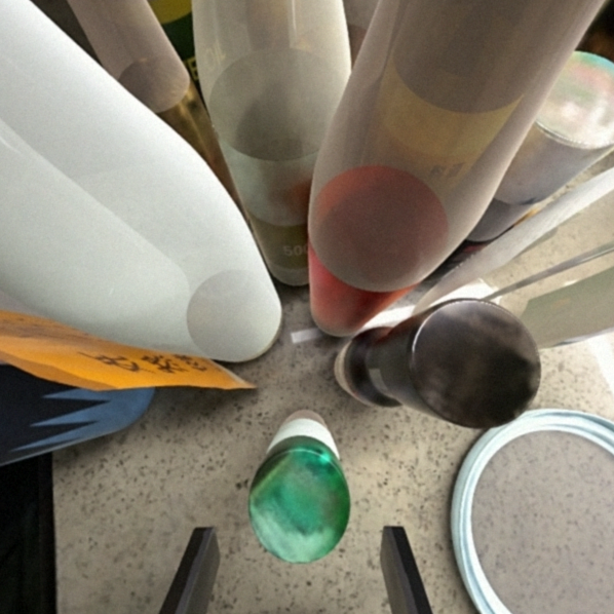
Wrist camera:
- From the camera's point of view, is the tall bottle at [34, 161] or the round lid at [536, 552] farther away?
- The round lid.
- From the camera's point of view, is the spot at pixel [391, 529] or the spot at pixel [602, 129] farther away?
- The spot at pixel [602, 129].
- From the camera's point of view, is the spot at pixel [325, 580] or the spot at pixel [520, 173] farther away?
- The spot at pixel [325, 580].
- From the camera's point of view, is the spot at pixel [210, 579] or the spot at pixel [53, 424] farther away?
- The spot at pixel [53, 424].
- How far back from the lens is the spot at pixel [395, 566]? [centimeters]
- 6.5 centimeters.
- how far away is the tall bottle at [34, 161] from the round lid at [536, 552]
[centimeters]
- 33.5 centimeters.
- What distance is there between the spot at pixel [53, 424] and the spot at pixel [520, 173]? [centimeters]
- 27.4 centimeters.
